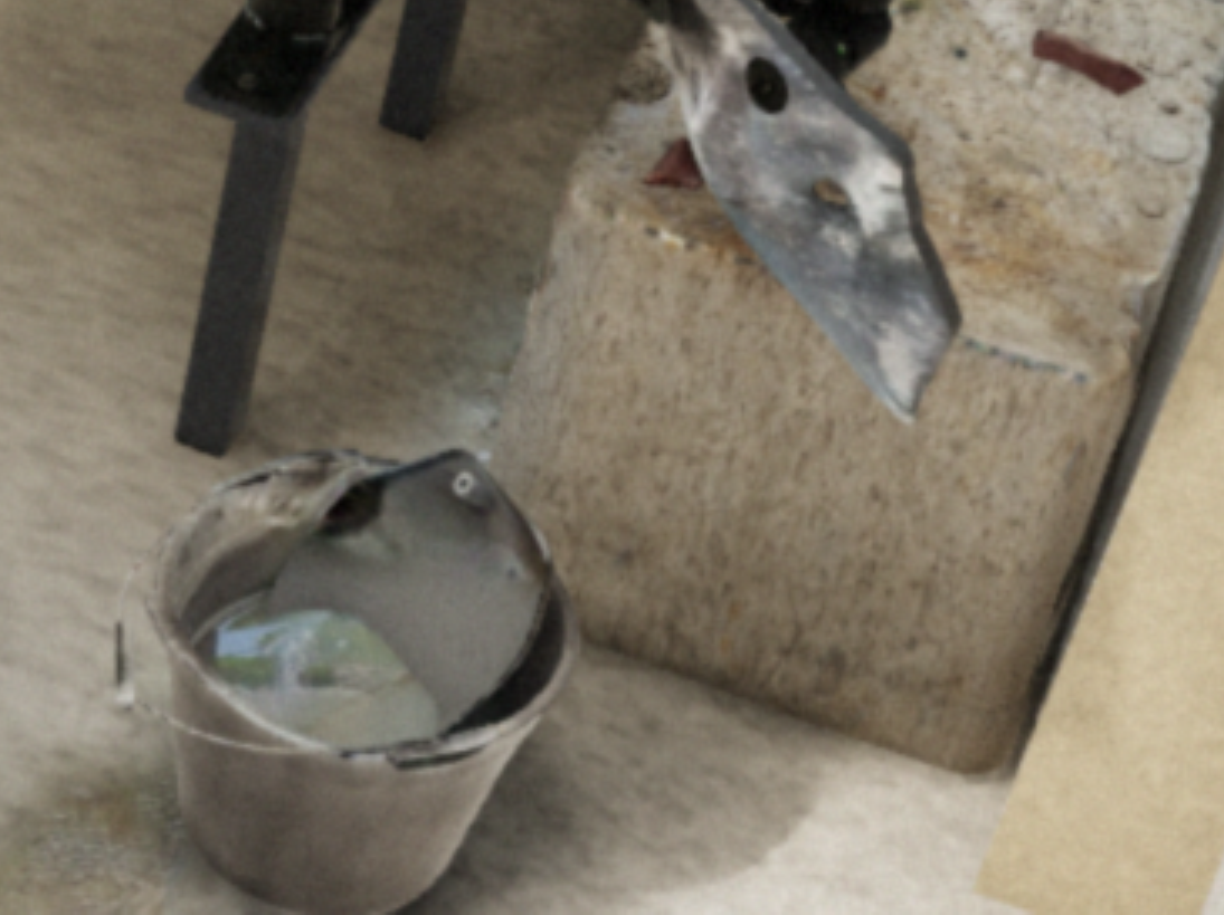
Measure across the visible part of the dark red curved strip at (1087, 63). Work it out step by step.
Real span ≈ 8.7 cm
Edges: (1033, 37), (1136, 86)
Apparent span = √((1136 - 1033)² + (86 - 37)²) = 114 px
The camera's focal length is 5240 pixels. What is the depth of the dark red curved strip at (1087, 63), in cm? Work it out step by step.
Distance = focal length · real span / apparent span = 5240 · 8.7 / 114 = 399.9 cm
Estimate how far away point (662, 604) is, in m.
3.875
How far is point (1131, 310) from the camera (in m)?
3.729
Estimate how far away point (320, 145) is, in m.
4.346
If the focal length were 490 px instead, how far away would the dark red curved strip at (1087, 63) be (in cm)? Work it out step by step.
Distance = focal length · real span / apparent span = 490 · 8.7 / 114 = 37.4 cm
